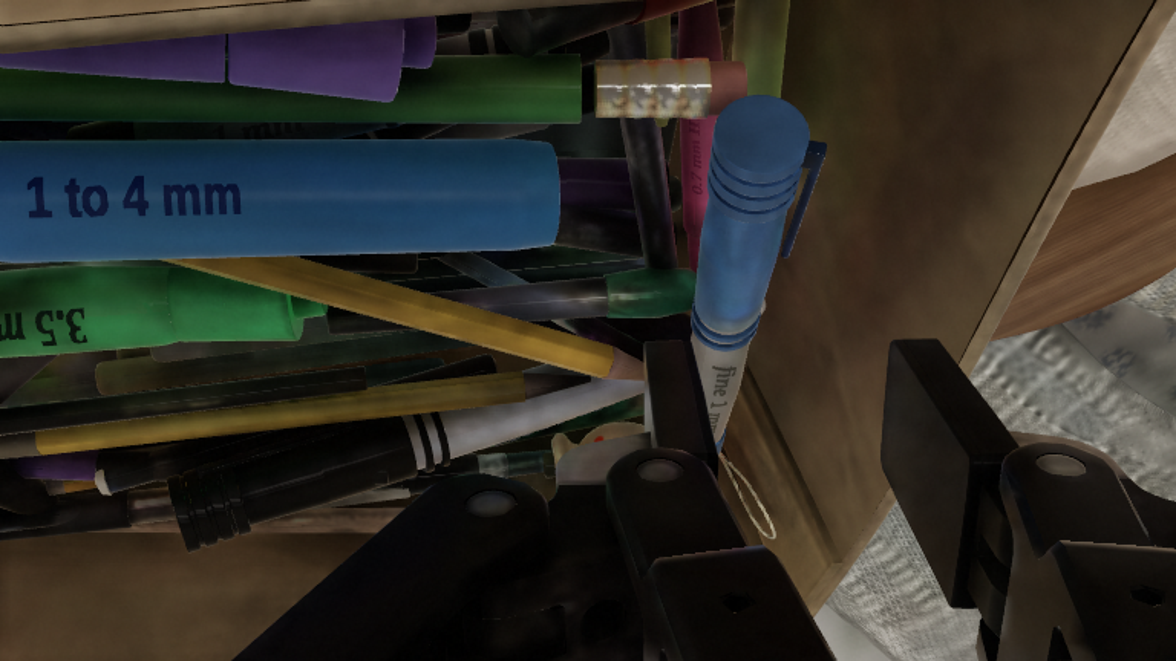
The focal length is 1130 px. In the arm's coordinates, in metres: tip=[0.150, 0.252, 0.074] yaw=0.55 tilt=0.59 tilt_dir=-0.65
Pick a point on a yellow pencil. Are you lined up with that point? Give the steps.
Yellow pencil: at (480, 323)
Going straight down, the gripper lands at: (732, 276)
Offset right in the image ≈ -0.039 m
Offset up in the image ≈ -0.036 m
Image right, in the arm's axes = (cos(yaw), sin(yaw)) = (cos(0.55), sin(0.55)) = (0.853, 0.523)
Image up, in the arm's axes = (-sin(yaw), cos(yaw)) = (-0.523, 0.853)
Move = offset right × image right + offset up × image up = -0.039 × (0.853, 0.523) + (-0.036) × (-0.523, 0.853) = (-0.014, -0.051) m
Target = tip + move = (0.150, 0.252) + (-0.014, -0.051) = (0.136, 0.201) m
Distance to move = √((-0.014)² + (-0.051)²) = 0.053 m
Lined up (within 0.02 m)? 0.053 ≥ 0.02, so no
